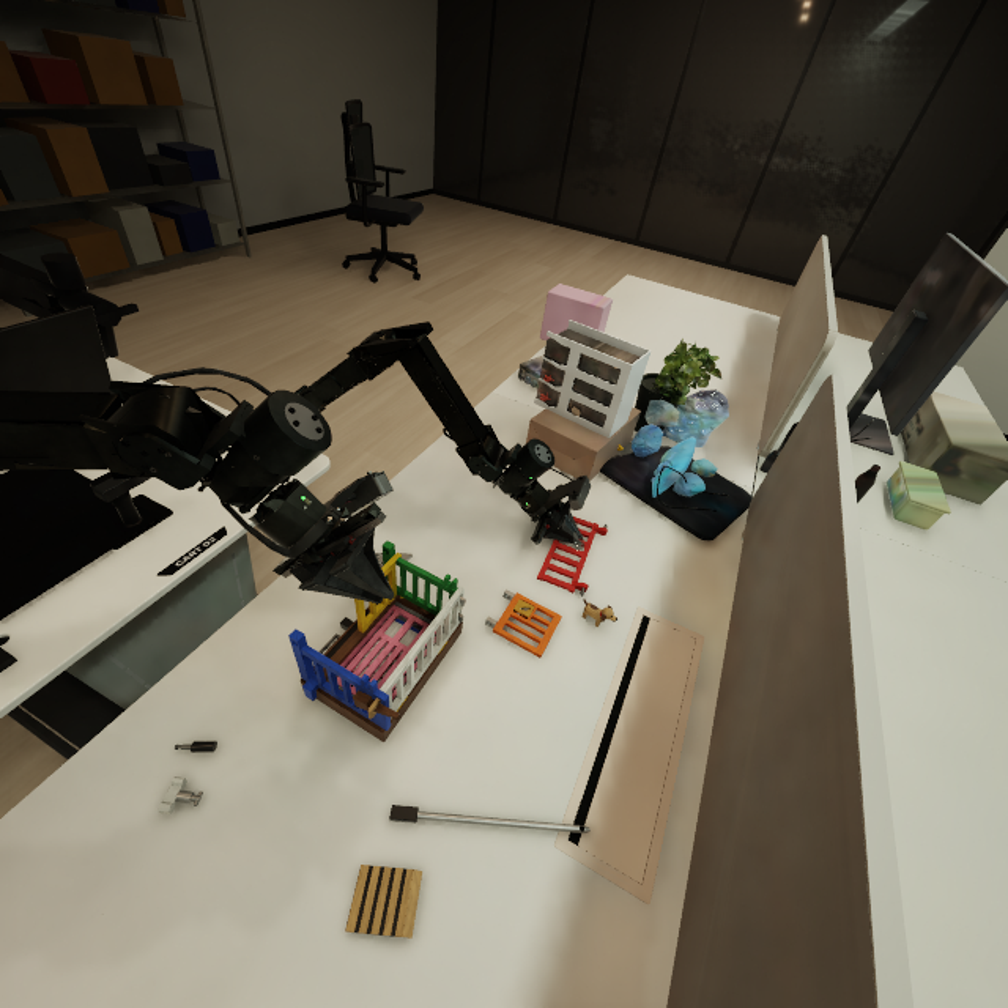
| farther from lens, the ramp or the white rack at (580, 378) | The white rack. |
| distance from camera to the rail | 57.4 centimeters. |
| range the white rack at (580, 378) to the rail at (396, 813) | 84.0 centimeters. |
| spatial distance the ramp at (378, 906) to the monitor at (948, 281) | 170.3 centimeters. |
